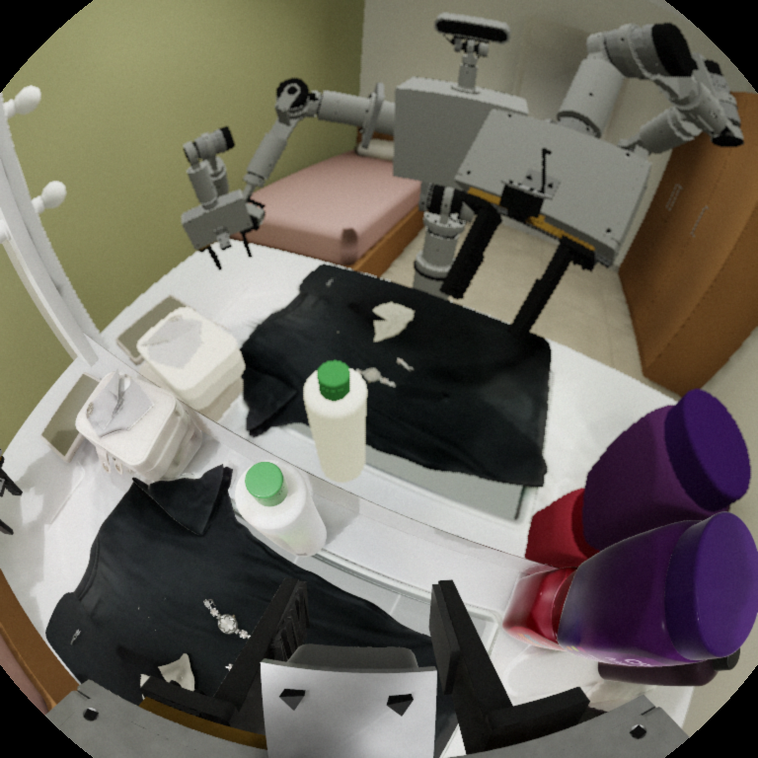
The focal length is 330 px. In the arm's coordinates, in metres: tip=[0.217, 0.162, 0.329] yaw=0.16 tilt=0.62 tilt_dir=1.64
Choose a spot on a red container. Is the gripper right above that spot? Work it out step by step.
Red container: pixel (528, 626)
Where the gripper would land: (360, 600)
Error right in the image ≈ 0.179 m
Error up in the image ≈ -0.045 m
Image right, in the arm's axes = (cos(yaw), sin(yaw)) = (cos(0.16), sin(0.16)) = (0.987, 0.159)
Image up, in the arm's axes = (-sin(yaw), cos(yaw)) = (-0.159, 0.987)
Move = error right × image right + error up × image up = 0.179 × (0.987, 0.159) + (-0.045) × (-0.159, 0.987) = (0.184, -0.016) m
New position = tip + move = (0.217, 0.162) + (0.184, -0.016) = (0.401, 0.146) m
Length of the move = √(0.184² + (-0.016)²) = 0.185 m
Lined up (within 0.02 m)? 0.185 ≥ 0.02, so no
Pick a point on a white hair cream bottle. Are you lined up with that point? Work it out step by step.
White hair cream bottle: pixel (301, 534)
Where the gripper would land: (360, 600)
Error right in the image ≈ -0.061 m
Error up in the image ≈ 0.066 m
Image right, in the arm's axes = (cos(yaw), sin(yaw)) = (cos(0.16), sin(0.16)) = (0.987, 0.159)
Image up, in the arm's axes = (-sin(yaw), cos(yaw)) = (-0.159, 0.987)
Move = error right × image right + error up × image up = -0.061 × (0.987, 0.159) + 0.066 × (-0.159, 0.987) = (-0.071, 0.055) m
New position = tip + move = (0.217, 0.162) + (-0.071, 0.055) = (0.146, 0.217) m
Length of the move = √((-0.071)² + 0.055²) = 0.090 m
Lined up (within 0.02 m)? 0.090 ≥ 0.02, so no
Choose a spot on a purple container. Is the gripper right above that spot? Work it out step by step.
Purple container: pixel (612, 601)
Where the gripper would land: (360, 600)
Error right in the image ≈ 0.173 m
Error up in the image ≈ -0.024 m
Image right, in the arm's axes = (cos(yaw), sin(yaw)) = (cos(0.16), sin(0.16)) = (0.987, 0.159)
Image up, in the arm's axes = (-sin(yaw), cos(yaw)) = (-0.159, 0.987)
Move = error right × image right + error up × image up = 0.173 × (0.987, 0.159) + (-0.024) × (-0.159, 0.987) = (0.175, 0.004) m
New position = tip + move = (0.217, 0.162) + (0.175, 0.004) = (0.392, 0.166) m
Length of the move = √(0.175² + 0.004²) = 0.175 m
Lined up (within 0.02 m)? 0.175 ≥ 0.02, so no
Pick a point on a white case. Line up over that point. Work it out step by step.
White case: pixel (133, 444)
Where the gripper would land: (360, 600)
Error right in the image ≈ -0.311 m
Error up in the image ≈ 0.148 m
Image right, in the arm's axes = (cos(yaw), sin(yaw)) = (cos(0.16), sin(0.16)) = (0.987, 0.159)
Image up, in the arm's axes = (-sin(yaw), cos(yaw)) = (-0.159, 0.987)
Move = error right × image right + error up × image up = -0.311 × (0.987, 0.159) + 0.148 × (-0.159, 0.987) = (-0.330, 0.097) m
New position = tip + move = (0.217, 0.162) + (-0.330, 0.097) = (-0.113, 0.259) m
Length of the move = √((-0.330)² + 0.097²) = 0.344 m
Already lined up (within 0.02 m)? 0.344 ≥ 0.02, so no
